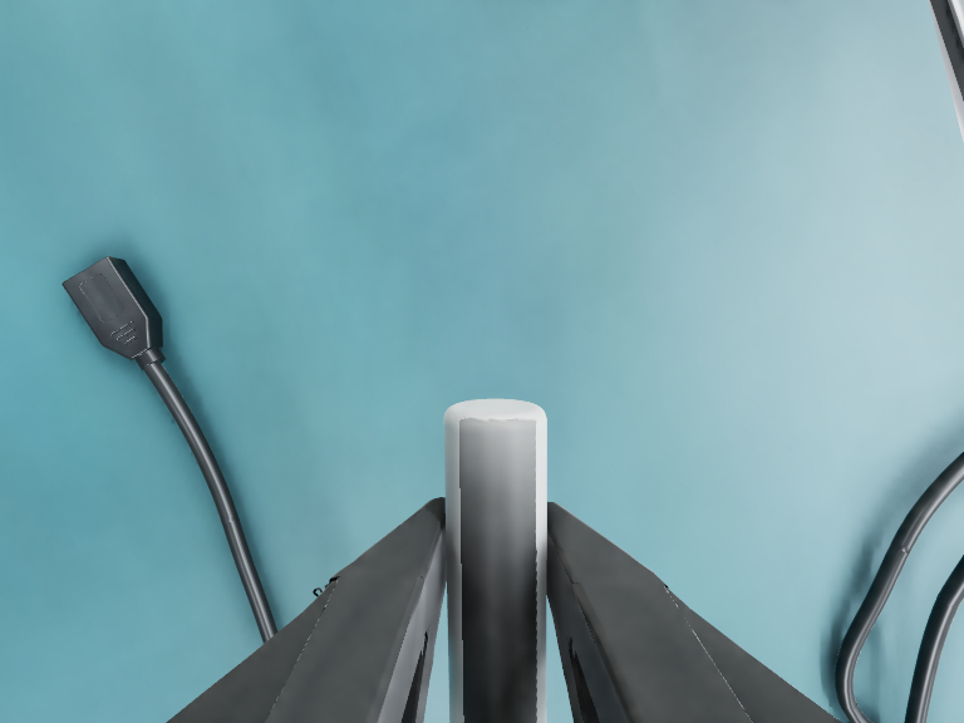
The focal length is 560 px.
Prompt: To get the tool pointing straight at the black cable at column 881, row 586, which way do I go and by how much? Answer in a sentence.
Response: That's 5.0 in right and 3.1 in down.

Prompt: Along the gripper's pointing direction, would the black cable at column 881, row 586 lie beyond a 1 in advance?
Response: yes

